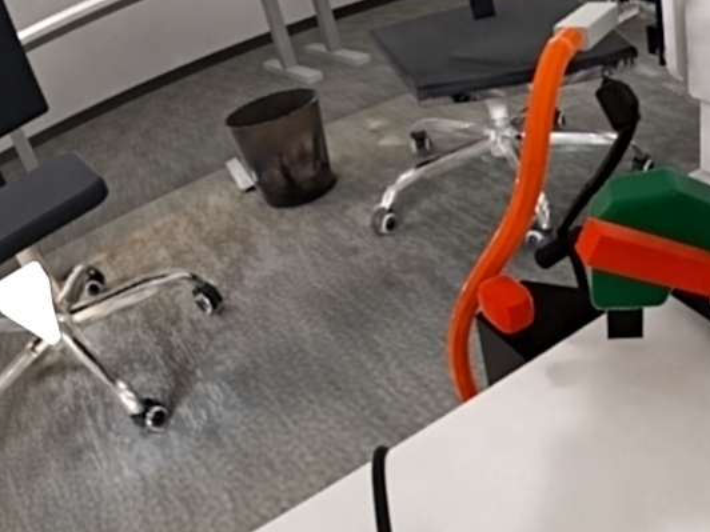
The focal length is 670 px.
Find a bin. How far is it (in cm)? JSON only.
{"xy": [274, 128], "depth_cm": 178.3}
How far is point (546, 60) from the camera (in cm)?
15.6
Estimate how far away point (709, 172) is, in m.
0.182
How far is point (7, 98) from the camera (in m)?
1.410
